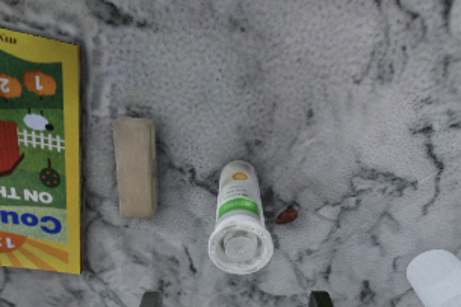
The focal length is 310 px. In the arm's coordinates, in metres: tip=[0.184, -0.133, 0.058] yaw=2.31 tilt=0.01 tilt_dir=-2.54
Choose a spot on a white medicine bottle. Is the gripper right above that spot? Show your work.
White medicine bottle: at (239, 177)
Spot straight below the gripper: (236, 253)
Error right in the picture: about 0.003 m
Error up in the picture: about 0.016 m
Picture right, in the arm's axes = (cos(yaw), sin(yaw)) = (cos(2.31), sin(2.31)) = (-0.674, 0.739)
Picture up, in the arm's axes = (-sin(yaw), cos(yaw)) = (-0.739, -0.674)
Move = error right * picture right + error up * picture up = 0.003 * (-0.674, 0.739) + 0.016 * (-0.739, -0.674) = (-0.014, -0.009) m
Goal = tip + move = (0.184, -0.133) + (-0.014, -0.009) = (0.170, -0.142) m
Distance to move = sqrt((-0.014)^2 + (-0.009)^2) = 0.017 m
Lined up (within 0.02 m)? 0.017 < 0.02, so yes
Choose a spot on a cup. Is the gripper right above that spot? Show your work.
Cup: at (437, 283)
Spot straight below the gripper: (236, 253)
Error right in the picture: about 0.160 m
Error up in the picture: about -0.074 m
Picture right, in the arm's axes = (cos(yaw), sin(yaw)) = (cos(2.31), sin(2.31)) = (-0.674, 0.739)
Picture up, in the arm's axes = (-sin(yaw), cos(yaw)) = (-0.739, -0.674)
Move = error right * picture right + error up * picture up = 0.160 * (-0.674, 0.739) + (-0.074) * (-0.739, -0.674) = (-0.053, 0.168) m
Goal = tip + move = (0.184, -0.133) + (-0.053, 0.168) = (0.131, 0.035) m
Distance to move = sqrt((-0.053)^2 + 0.168^2) = 0.176 m
Lined up (within 0.02 m)? 0.176 >= 0.02, so no
